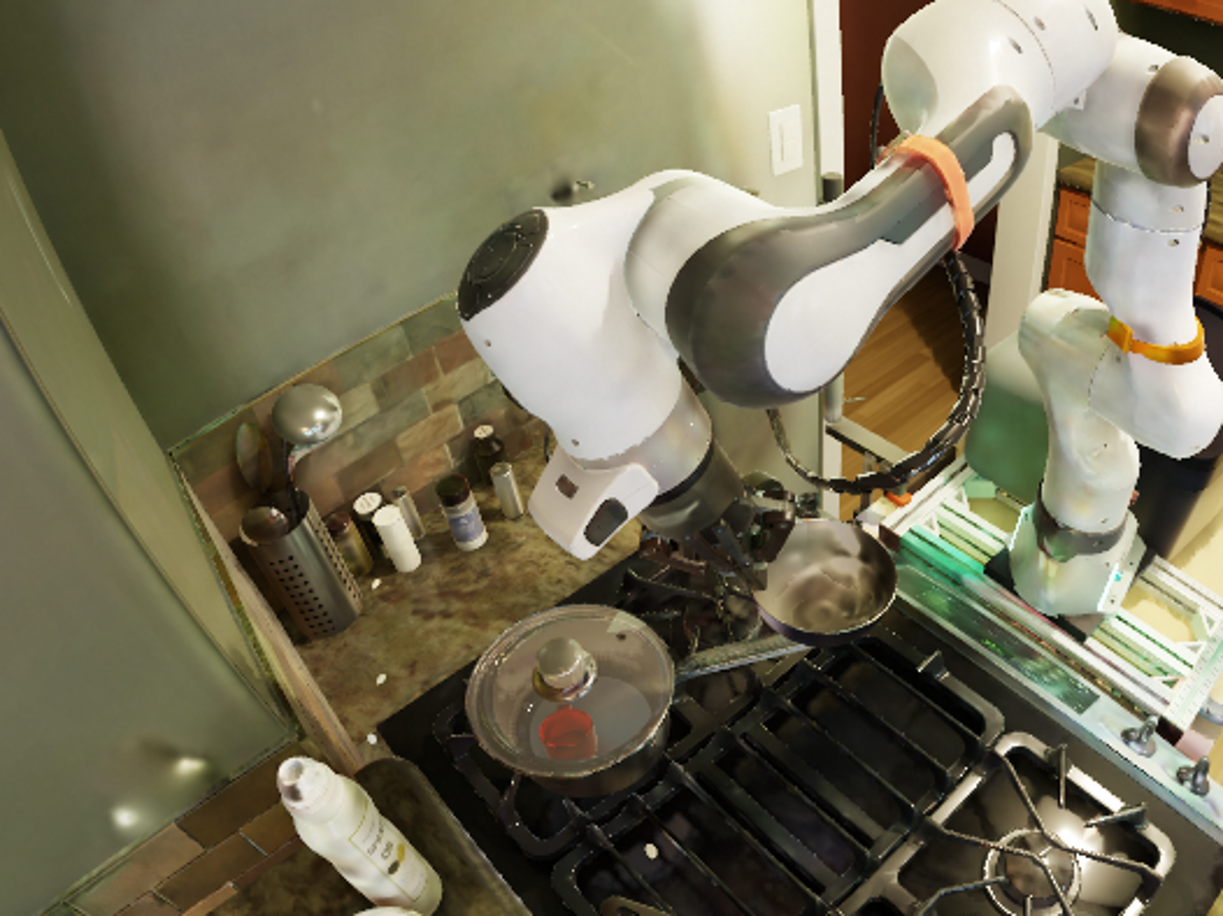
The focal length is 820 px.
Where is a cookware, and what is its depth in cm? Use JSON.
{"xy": [554, 726], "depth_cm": 67.9}
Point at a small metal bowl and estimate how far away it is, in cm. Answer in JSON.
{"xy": [810, 587], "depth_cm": 69.8}
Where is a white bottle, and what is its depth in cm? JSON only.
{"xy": [356, 819], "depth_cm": 46.2}
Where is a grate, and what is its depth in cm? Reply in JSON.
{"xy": [1075, 779], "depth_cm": 72.7}
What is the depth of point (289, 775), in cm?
43.8
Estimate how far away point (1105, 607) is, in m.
0.946
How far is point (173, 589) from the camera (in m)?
0.439
